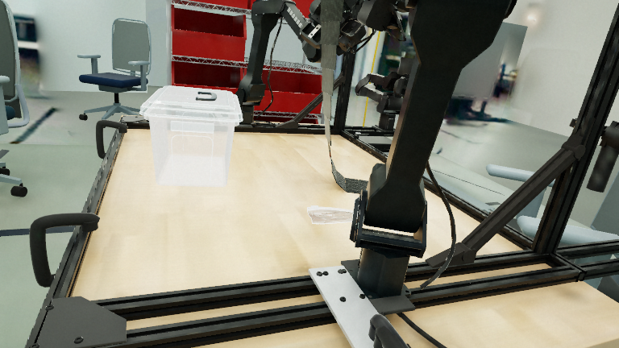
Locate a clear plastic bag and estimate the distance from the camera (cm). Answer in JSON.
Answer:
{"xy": [338, 216], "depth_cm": 63.7}

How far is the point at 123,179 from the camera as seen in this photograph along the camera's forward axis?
78.5 centimetres

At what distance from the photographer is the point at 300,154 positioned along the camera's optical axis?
1113mm

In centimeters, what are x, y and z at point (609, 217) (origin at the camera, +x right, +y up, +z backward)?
(107.8, -15.8, -134.8)

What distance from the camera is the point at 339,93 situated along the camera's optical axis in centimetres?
135.6

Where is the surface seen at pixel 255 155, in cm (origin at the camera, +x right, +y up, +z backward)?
(-15.2, 5.1, -104.5)

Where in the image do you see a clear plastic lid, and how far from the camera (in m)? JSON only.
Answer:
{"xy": [190, 103], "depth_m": 0.726}

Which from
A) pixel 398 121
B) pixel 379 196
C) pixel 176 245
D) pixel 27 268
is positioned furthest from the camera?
pixel 27 268

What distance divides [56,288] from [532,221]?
109.1cm

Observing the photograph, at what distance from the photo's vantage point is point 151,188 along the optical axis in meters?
0.76

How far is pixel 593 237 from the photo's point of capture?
98.8 cm

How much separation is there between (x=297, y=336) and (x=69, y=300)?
250 mm

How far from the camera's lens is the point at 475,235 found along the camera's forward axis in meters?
0.59

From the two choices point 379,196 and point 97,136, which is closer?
point 379,196

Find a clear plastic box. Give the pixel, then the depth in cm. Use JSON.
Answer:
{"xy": [180, 154], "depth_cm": 75.0}

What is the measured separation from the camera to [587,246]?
2.280 ft

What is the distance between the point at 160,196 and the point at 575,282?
29.19 inches

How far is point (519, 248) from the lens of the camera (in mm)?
700

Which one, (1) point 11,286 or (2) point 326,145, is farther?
(1) point 11,286

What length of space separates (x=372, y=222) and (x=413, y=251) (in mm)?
60
